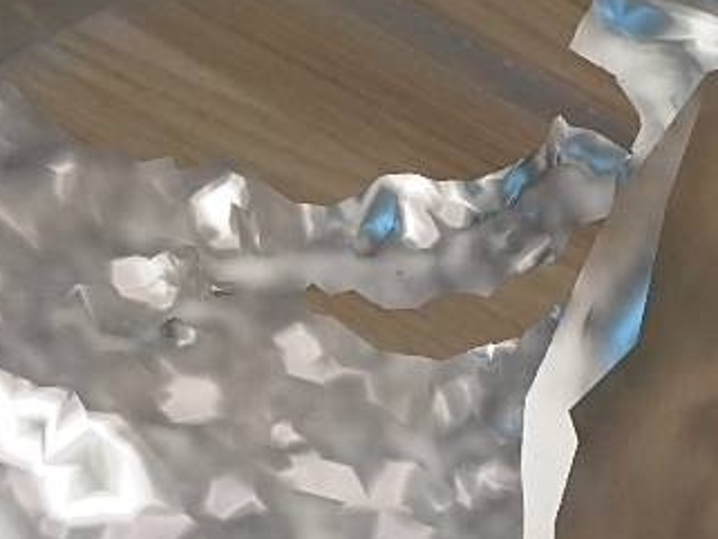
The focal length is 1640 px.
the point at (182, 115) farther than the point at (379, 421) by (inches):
5.9
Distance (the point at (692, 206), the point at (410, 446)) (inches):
3.6
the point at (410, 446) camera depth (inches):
7.2
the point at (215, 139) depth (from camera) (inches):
13.2
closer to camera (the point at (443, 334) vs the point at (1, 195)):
point at (1, 195)
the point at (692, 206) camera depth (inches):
3.8
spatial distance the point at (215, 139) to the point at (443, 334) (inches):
2.5
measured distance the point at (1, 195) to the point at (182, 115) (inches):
5.8
